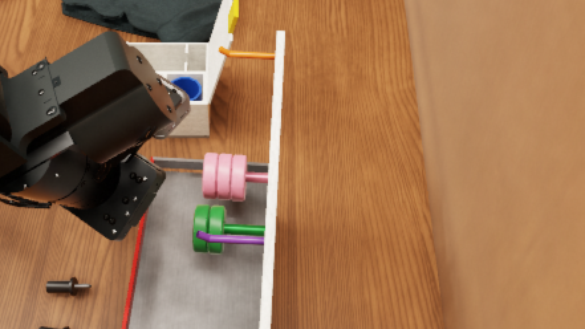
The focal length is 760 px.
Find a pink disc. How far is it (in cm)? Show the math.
Pixel: (208, 187)
Edge pixels: (209, 198), (210, 152)
Size in the image = sqrt((210 - 209)^2 + (198 - 152)^2) = 46 px
Actual size: about 4.6 cm
Depth = focal length * actual size / size in the image = 760 * 4.6 / 46 = 76.0 cm
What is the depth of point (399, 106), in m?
1.01
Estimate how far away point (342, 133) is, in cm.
98.3
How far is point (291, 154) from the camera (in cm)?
95.9
